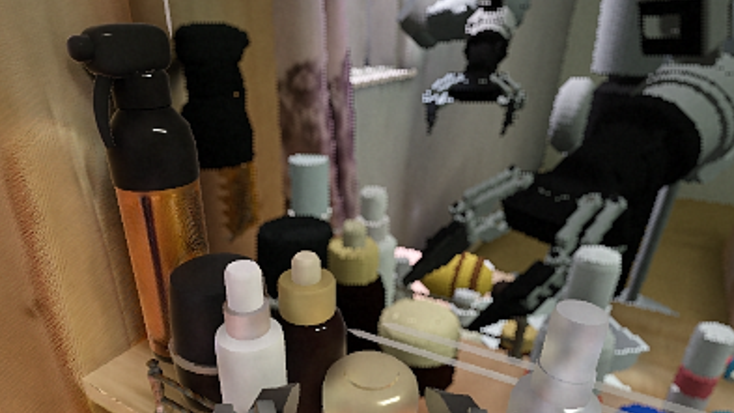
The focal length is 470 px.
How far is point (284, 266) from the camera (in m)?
0.292
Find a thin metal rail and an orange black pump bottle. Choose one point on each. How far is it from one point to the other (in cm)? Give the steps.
Thin metal rail: at (154, 376), depth: about 26.4 cm
Orange black pump bottle: at (157, 199), depth: about 26.7 cm
Offset in the image plane: about 10.0 cm
Depth offset = 26.7 - 26.4 = 0.3 cm
Straight-line distance = sqrt(offset in the image plane^2 + depth offset^2) = sqrt(10.0^2 + 0.3^2) = 10.0 cm
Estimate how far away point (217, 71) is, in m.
0.261
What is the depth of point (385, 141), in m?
0.221
